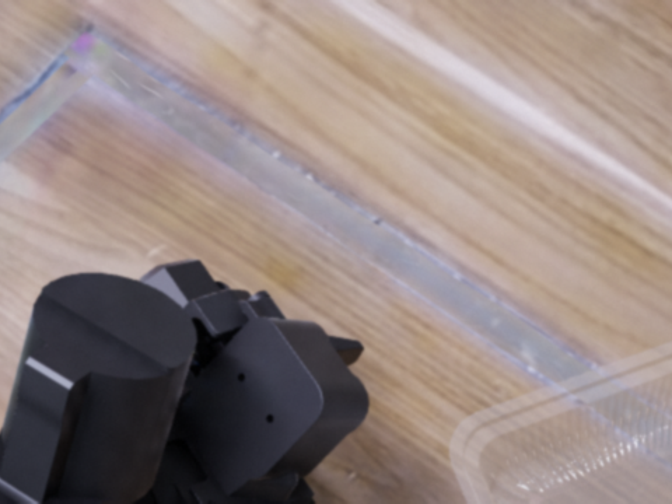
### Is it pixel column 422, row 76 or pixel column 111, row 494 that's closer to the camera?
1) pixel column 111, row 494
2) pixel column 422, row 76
1

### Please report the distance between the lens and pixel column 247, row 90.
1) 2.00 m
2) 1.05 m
2

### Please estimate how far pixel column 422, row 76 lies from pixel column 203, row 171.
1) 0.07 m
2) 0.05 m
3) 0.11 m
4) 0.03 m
3

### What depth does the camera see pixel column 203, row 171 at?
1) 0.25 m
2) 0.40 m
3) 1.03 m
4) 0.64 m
3

